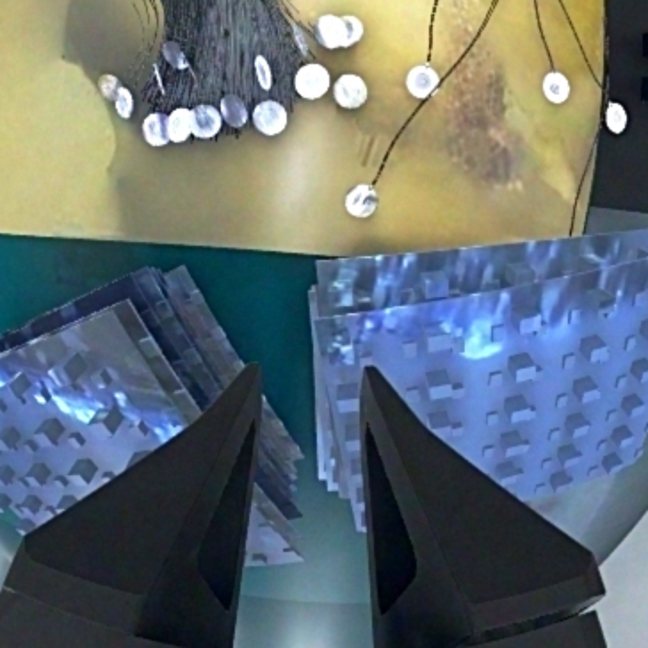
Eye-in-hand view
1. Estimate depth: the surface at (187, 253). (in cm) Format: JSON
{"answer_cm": 20.7}
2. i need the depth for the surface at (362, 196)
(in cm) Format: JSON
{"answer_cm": 18.6}
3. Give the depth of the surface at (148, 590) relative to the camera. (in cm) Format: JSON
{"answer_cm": 3.6}
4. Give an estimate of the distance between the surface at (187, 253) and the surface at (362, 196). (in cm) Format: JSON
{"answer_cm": 9.7}
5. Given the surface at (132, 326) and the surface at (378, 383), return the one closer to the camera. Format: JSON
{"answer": "surface at (378, 383)"}
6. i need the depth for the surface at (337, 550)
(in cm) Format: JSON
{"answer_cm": 34.4}
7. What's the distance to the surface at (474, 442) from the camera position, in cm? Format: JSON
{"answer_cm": 19.4}
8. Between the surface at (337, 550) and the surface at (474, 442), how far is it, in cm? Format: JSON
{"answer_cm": 22.2}
